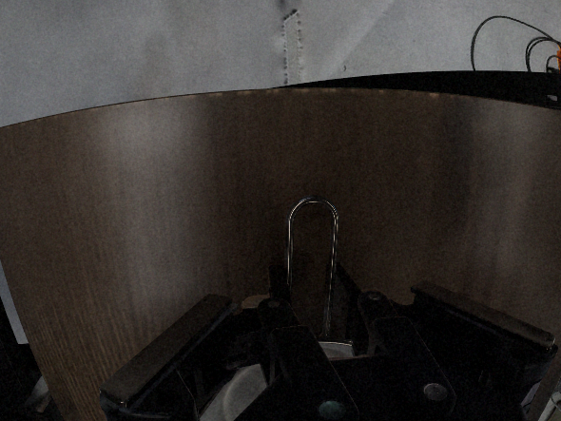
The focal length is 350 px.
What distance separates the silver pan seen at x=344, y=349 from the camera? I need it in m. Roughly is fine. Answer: 0.17
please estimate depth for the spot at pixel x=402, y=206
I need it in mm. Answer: 177
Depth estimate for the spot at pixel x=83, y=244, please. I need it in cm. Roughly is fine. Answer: 16
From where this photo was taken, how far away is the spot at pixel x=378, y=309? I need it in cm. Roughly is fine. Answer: 12
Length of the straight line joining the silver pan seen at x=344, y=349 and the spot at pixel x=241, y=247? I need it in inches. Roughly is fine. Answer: 3
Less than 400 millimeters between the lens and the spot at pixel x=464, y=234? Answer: yes
